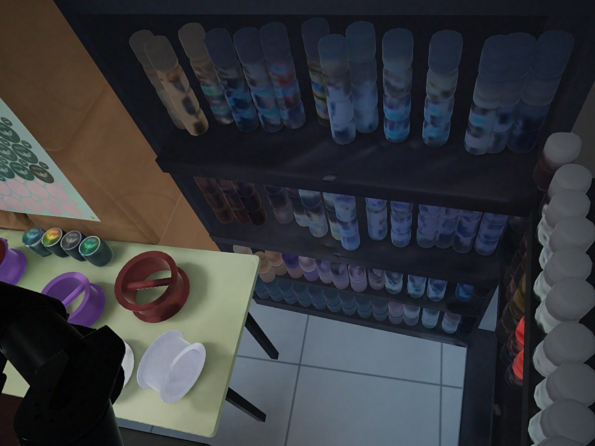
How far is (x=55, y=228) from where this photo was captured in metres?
1.126

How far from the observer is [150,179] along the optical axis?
106.7 cm

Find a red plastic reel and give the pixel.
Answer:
(134, 281)

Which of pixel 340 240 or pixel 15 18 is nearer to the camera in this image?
pixel 15 18

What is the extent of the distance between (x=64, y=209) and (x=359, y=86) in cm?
66.2

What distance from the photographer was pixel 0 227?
3.983 feet

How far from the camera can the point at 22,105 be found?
76.3cm

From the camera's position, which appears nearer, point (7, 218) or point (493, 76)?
point (493, 76)

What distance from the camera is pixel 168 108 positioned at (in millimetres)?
1022

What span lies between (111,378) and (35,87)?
594 mm

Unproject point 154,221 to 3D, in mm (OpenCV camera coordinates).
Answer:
(-351, -4, 1096)

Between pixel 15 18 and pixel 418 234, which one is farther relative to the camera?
pixel 418 234

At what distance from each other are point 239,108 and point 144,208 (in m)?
0.329

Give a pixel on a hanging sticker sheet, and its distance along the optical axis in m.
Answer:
(40,194), 0.925 m

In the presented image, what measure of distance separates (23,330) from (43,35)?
0.537 meters

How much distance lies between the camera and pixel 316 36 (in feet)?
2.632

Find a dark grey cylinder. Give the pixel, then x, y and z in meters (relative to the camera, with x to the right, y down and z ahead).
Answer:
(97, 252), at (-0.481, 0.070, 1.069)

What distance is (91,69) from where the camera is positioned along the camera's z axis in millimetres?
901

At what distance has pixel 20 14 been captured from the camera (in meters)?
0.737

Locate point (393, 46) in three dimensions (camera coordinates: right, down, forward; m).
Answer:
(0.160, -0.294, 0.743)
